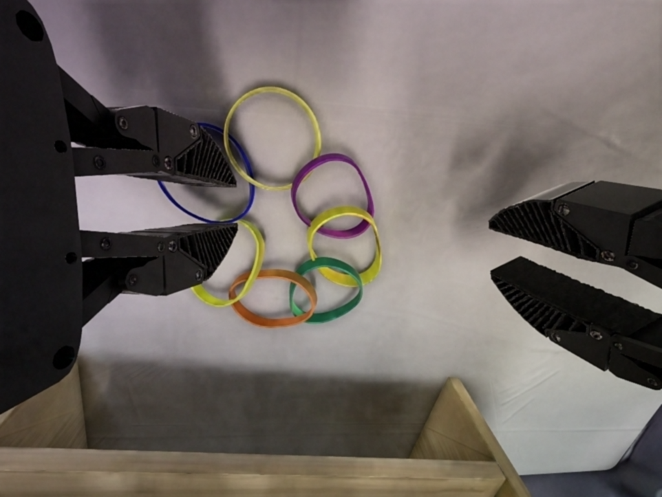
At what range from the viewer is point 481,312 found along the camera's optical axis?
314 mm

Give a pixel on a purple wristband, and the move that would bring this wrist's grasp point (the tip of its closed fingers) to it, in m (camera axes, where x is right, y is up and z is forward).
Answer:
[296, 183], offset (0.046, 0.018, 0.021)

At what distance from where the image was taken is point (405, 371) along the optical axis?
33.6 centimetres

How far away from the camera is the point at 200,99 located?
21.1 centimetres

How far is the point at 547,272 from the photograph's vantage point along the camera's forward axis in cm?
18.6

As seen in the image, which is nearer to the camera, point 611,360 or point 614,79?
point 611,360

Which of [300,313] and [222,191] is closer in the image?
[222,191]

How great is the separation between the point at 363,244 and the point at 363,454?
0.944 feet

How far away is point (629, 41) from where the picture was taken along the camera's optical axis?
8.87 inches

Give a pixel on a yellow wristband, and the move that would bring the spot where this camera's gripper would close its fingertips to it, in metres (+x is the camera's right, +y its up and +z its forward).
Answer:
(204, 298), offset (-0.033, -0.068, 0.059)

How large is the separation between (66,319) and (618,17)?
1.152ft

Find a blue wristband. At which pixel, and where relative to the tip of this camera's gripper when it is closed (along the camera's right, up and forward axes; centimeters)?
(165,191), offset (-3.8, 1.0, 0.9)

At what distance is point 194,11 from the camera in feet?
0.627

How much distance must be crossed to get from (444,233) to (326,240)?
4.14 inches

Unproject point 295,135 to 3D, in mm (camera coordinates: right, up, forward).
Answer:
(-26, 83, 227)

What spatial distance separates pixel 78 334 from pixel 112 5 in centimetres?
21.3

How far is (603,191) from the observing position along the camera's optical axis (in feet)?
0.441

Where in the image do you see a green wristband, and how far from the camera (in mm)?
[330,263], 246 mm

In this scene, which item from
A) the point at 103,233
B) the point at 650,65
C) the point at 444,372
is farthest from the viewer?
the point at 444,372

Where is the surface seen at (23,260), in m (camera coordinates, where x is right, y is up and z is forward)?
(-0.061, -0.002, 0.061)

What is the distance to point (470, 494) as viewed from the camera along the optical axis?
0.255 meters

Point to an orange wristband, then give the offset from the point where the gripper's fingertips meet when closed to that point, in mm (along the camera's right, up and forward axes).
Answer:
(267, 324), offset (14, -94, 81)
